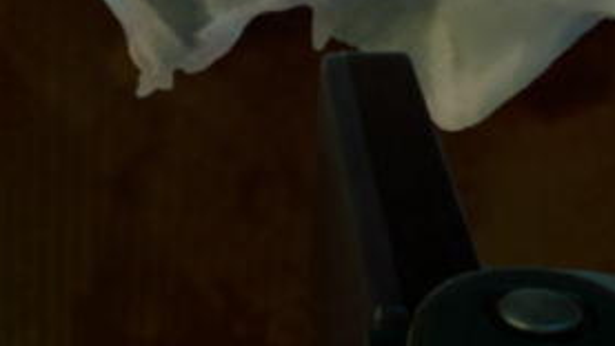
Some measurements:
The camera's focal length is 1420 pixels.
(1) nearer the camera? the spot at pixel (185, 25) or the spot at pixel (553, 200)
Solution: the spot at pixel (185, 25)
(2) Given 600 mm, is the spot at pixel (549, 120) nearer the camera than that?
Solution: yes
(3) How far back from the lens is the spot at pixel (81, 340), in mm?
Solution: 244 mm
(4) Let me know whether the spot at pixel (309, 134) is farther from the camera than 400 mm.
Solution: no
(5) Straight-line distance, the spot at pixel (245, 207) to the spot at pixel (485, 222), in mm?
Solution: 42 mm
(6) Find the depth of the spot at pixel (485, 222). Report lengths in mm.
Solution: 249 mm
